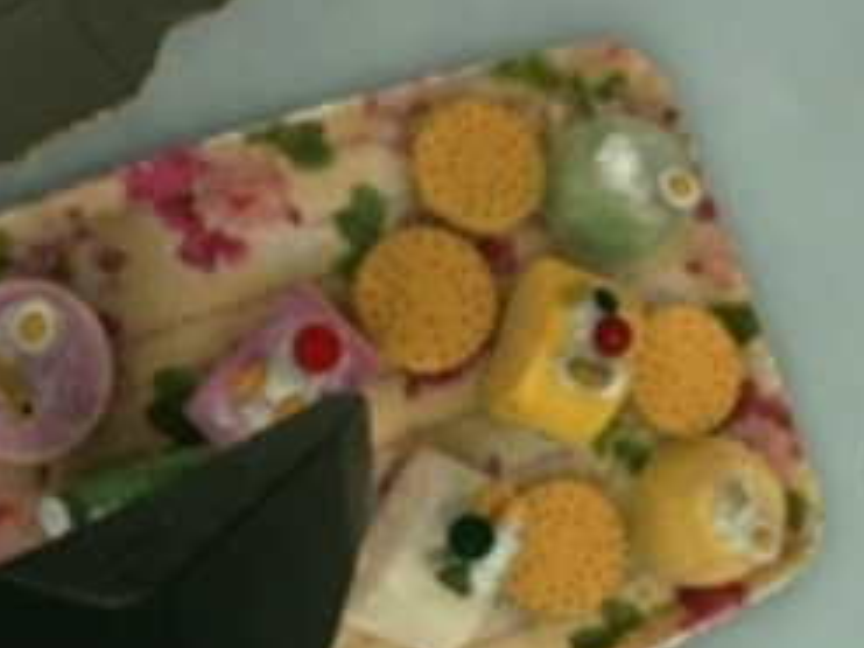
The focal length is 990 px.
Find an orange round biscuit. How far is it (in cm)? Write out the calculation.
Location: (491, 162)
Endpoints: (426, 119), (524, 216)
Size in the image = sqrt((524 - 426)**2 + (216 - 119)**2) = 138 px
True size ~ 4.8 cm
Distance from the camera = focal length * true size / size in the image = 990 * 4.8 / 138 = 34.4 cm
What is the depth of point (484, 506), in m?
0.28
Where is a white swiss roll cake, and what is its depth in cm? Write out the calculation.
Location: (442, 530)
Endpoints: (395, 642), (474, 473)
Size in the image = sqrt((474 - 395)**2 + (642 - 473)**2) = 187 px
True size ~ 5.7 cm
Distance from the camera = focal length * true size / size in the image = 990 * 5.7 / 187 = 30.2 cm
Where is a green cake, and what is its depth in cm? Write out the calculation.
Location: (599, 176)
Endpoints: (561, 244), (671, 135)
Size in the image = sqrt((671 - 561)**2 + (244 - 135)**2) = 155 px
True size ~ 5.5 cm
Distance from the camera = focal length * true size / size in the image = 990 * 5.5 / 155 = 35.1 cm
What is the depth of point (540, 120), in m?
0.36
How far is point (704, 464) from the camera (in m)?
0.34
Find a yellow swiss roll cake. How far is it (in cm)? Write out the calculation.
Location: (592, 362)
Endpoints: (539, 434), (592, 277)
Size in the image = sqrt((592 - 539)**2 + (434 - 277)**2) = 166 px
True size ~ 5.4 cm
Distance from the camera = focal length * true size / size in the image = 990 * 5.4 / 166 = 32.2 cm
